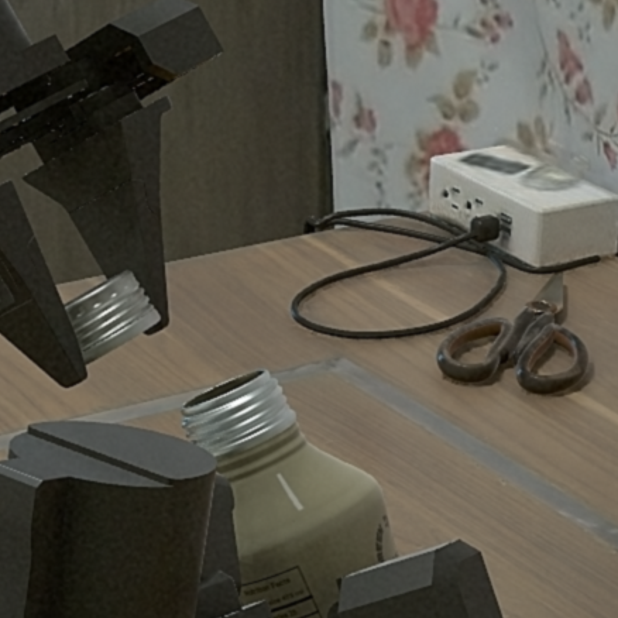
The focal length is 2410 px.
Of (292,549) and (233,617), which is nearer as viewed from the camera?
(233,617)

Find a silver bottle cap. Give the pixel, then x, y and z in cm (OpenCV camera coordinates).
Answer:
[93, 320], at (-7.1, 0.4, 79.9)

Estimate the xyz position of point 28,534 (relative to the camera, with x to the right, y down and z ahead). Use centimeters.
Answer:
(-7.3, 5.8, 62.7)

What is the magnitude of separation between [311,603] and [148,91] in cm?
20.6

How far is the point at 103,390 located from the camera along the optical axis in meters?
1.485

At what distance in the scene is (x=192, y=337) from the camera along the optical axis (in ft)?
5.127

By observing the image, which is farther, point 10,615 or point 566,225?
point 566,225

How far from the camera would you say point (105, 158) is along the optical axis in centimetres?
82.0

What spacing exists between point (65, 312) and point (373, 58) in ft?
3.696

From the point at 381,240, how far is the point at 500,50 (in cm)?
18.2

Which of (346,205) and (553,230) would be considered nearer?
(553,230)

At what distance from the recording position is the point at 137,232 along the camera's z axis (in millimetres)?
820

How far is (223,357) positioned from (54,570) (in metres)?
0.896

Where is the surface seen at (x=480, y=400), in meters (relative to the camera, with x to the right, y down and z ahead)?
(0.105, 0.056, 1.469)

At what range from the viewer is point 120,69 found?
850 mm

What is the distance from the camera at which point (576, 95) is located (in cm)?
172.1

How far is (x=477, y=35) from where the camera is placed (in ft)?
5.938

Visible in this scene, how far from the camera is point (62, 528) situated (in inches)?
25.01
